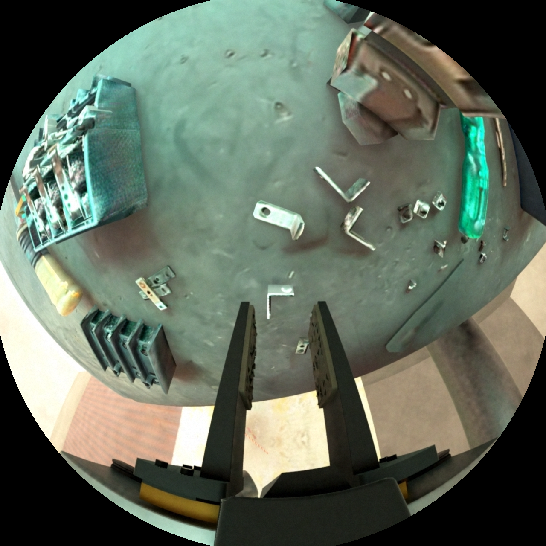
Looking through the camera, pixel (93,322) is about 12.0 centimetres away.
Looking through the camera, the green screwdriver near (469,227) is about 7.3 centimetres away.
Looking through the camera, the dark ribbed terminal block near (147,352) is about 11.5 centimetres away.
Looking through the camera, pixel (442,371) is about 24.9 centimetres away.
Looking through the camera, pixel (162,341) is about 14.0 centimetres away.
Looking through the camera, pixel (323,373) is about 6.7 centimetres away.
